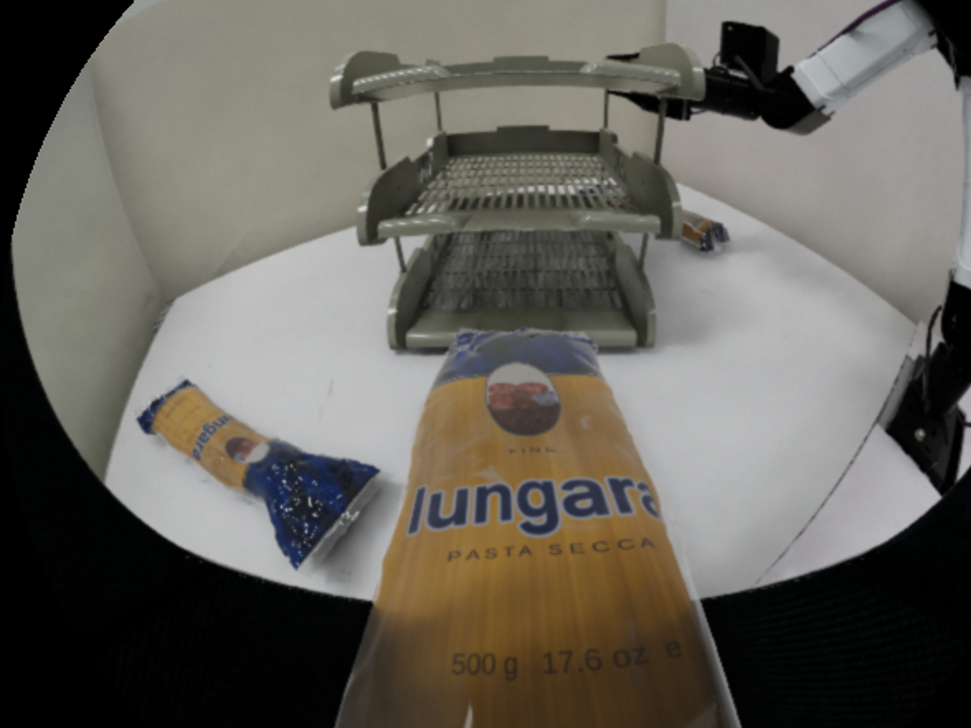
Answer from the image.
Checking alignment with the pasta bag near (x=274, y=481): does the arm go left or right? -> left
